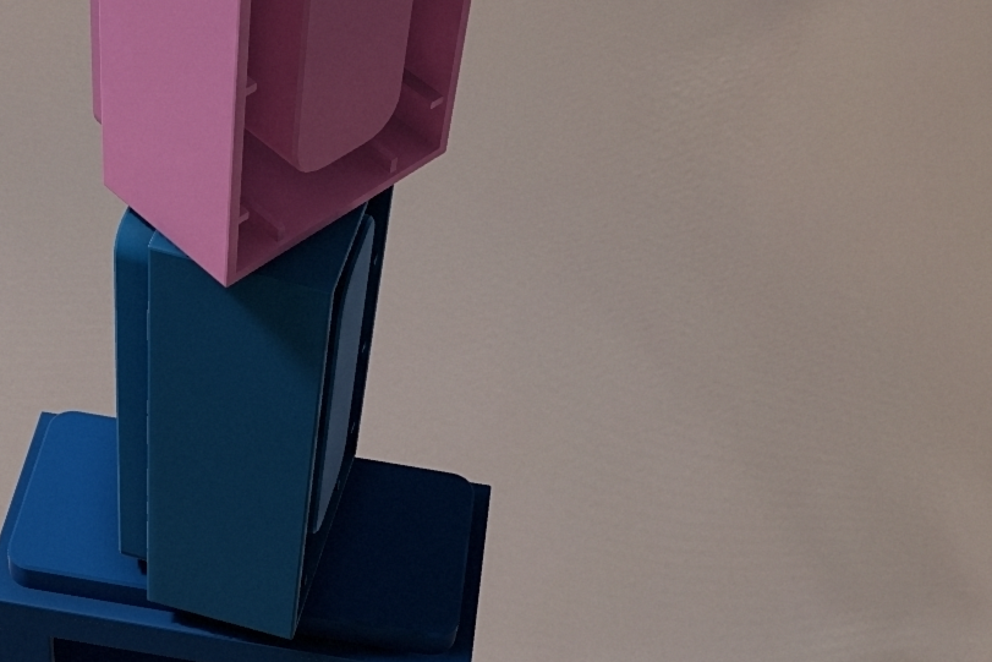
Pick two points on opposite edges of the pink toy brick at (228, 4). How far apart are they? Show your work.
Physical span ≈ 3.7 cm
Edges: (90, 4), (470, 4)
Span in pixels = 470 − 90 = 380 px
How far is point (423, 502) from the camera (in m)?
0.242
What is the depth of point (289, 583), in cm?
21.7
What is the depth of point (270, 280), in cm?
18.0
